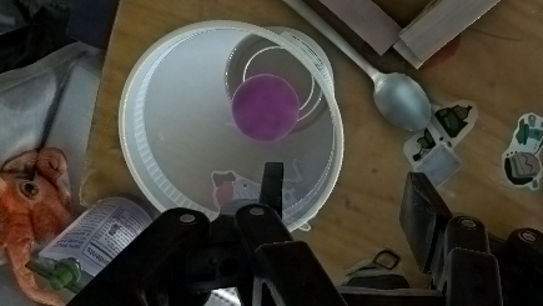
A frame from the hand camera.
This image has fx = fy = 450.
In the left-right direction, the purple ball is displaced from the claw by 0.036 meters left.
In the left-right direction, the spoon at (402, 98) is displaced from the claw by 0.066 meters right.
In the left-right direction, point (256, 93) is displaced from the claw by 0.041 meters left.
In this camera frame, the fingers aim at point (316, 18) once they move up.
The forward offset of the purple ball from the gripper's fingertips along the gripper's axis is 0.139 meters.
